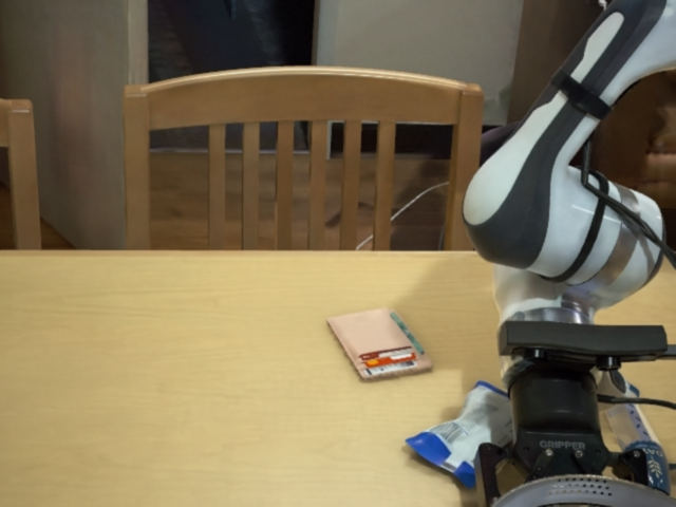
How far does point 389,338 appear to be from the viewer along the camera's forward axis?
128.5 cm

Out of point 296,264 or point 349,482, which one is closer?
point 349,482

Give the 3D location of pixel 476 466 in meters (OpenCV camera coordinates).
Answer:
(0.116, 0.178, 1.065)

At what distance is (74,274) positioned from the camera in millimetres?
1382

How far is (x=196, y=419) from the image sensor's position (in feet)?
3.847

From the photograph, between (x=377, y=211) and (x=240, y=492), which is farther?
(x=377, y=211)

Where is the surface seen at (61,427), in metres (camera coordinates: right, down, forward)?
(-0.249, 0.157, 1.151)

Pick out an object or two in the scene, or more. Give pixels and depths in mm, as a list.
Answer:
- chair [21, 136]: 1535 mm
- pink wallet [371, 340]: 1282 mm

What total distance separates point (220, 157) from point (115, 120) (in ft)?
3.285

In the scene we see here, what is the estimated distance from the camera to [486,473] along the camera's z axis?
1.045 m

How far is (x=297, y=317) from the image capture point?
133.5 centimetres

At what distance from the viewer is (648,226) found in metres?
1.058

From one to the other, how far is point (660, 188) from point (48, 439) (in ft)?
5.941

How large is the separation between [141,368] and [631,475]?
474 mm

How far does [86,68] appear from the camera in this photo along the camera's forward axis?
2.655m

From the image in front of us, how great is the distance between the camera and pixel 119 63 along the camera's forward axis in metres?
2.529

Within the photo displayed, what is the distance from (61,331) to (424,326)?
0.372 m

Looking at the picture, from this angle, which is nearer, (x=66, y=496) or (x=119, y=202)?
(x=66, y=496)
